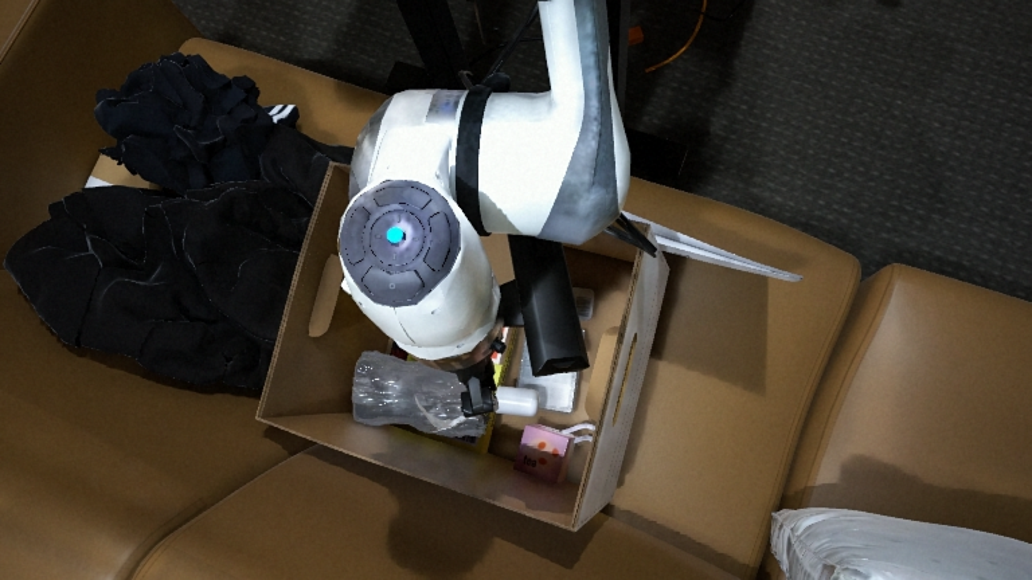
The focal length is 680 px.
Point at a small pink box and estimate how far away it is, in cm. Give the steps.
Position in the image: (546, 454)
Endpoints: (520, 445), (570, 460)
Apparent span = sqrt((570 - 520)^2 + (460 - 445)^2) = 52 px
Real span: about 7.2 cm
Depth = focal length * real span / apparent span = 680 * 7.2 / 52 = 94.2 cm
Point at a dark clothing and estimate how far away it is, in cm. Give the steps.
Position in the image: (165, 110)
Endpoints: (163, 186), (214, 69)
Apparent span = sqrt((214 - 163)^2 + (186 - 69)^2) = 128 px
Real span: about 17.4 cm
Depth = focal length * real span / apparent span = 680 * 17.4 / 128 = 92.4 cm
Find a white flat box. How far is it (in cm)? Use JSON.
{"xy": [714, 254], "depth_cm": 76.3}
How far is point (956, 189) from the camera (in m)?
1.43
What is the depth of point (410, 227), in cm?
37.6
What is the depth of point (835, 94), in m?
1.51
